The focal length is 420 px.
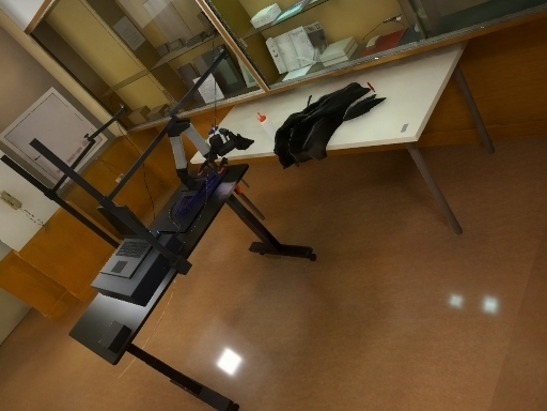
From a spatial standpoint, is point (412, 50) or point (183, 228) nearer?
point (412, 50)

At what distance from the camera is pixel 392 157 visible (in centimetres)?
300.5

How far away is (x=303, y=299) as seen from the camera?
2.586 metres

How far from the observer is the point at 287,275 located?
2822 millimetres

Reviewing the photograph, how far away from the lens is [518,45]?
2.031 metres

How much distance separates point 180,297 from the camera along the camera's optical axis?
3440 mm

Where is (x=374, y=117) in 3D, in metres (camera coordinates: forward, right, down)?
(2.021, 0.486, -0.424)

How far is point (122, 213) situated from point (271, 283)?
1308 mm

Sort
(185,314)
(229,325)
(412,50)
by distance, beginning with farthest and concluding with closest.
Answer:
(185,314)
(229,325)
(412,50)

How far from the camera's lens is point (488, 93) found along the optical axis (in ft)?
7.607

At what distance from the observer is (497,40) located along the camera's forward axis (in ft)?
6.770

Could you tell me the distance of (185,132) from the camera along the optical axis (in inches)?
87.98

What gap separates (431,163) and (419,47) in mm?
937

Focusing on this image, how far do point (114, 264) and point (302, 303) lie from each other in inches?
43.79

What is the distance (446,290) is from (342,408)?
0.749m

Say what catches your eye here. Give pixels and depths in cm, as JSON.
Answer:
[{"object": "black cloth", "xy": [298, 136], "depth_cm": 225.7}]

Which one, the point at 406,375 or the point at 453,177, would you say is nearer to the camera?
the point at 406,375

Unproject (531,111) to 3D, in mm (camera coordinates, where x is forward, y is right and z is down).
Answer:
(2271, 1395, -505)
